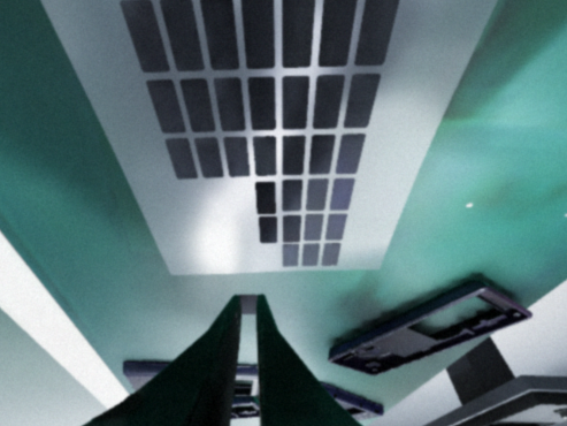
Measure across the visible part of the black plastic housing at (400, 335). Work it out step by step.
Physical size ≈ 12.7 cm
Endpoints: (329, 362), (506, 296)
Size in pixels = √((506 - 329)² + (362 - 296)²) = 189 px
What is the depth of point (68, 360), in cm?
23.7
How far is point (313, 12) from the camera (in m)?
0.07
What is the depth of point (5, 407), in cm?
34.2
